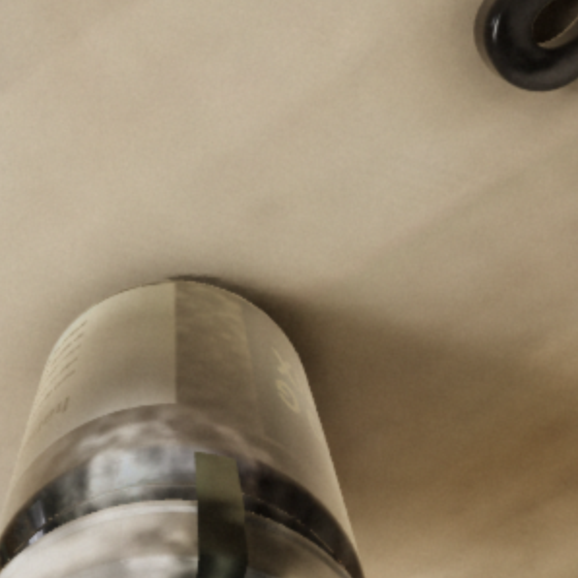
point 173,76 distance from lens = 6.9 in
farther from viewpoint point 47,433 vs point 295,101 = point 295,101
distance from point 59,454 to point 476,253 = 3.7 in
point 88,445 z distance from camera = 5.3 in
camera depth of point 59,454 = 5.4 in
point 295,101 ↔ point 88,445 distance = 3.1 in
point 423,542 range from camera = 8.6 in
